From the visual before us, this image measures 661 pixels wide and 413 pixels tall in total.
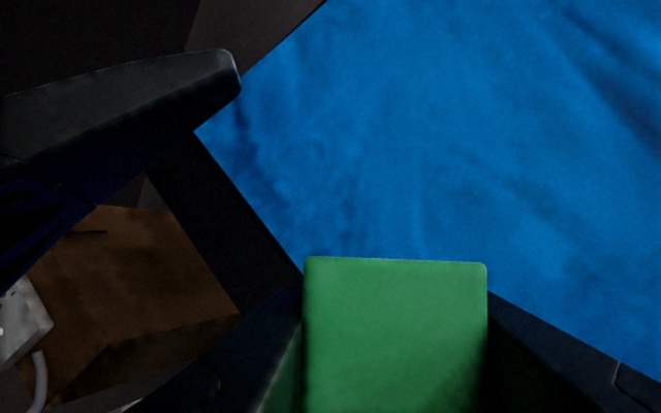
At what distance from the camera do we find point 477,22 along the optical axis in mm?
301

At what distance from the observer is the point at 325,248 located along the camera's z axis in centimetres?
31.6

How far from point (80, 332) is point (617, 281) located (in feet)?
2.033

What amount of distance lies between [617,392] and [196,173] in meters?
0.306

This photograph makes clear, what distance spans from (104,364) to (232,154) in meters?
0.512

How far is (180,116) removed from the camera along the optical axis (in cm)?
9.7

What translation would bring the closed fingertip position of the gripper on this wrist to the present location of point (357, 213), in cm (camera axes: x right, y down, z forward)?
(0.7, -1.7, 19.9)

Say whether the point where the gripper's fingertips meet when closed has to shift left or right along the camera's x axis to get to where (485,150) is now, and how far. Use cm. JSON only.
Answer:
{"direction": "right", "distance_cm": 7.1}

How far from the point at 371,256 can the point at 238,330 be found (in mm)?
225

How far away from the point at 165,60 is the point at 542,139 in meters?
0.237

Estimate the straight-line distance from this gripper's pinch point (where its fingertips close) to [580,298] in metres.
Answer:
0.203

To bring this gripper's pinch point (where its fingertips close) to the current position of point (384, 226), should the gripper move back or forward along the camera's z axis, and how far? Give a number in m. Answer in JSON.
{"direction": "forward", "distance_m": 0.195}

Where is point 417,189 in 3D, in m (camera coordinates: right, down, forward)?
(0.046, -0.009, 0.304)

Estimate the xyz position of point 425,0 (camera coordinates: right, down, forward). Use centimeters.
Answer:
(5.1, -11.0, 31.1)

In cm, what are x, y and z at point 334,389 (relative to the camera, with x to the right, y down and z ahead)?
(0.1, 2.8, 8.9)

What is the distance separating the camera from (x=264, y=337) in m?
0.082

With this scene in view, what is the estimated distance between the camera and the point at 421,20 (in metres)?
0.311

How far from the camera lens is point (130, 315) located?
0.756 metres

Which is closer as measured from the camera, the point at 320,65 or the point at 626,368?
the point at 626,368

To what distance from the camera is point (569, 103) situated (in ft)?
0.936

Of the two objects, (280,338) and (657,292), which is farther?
(657,292)

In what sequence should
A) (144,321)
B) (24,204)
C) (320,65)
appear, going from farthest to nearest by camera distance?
(144,321)
(320,65)
(24,204)

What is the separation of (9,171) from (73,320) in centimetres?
68.8

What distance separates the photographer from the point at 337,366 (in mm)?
89

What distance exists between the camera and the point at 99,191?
0.105 meters

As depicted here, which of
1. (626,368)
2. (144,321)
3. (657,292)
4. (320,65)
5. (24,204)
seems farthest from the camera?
(144,321)

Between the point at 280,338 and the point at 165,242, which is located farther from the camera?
the point at 165,242
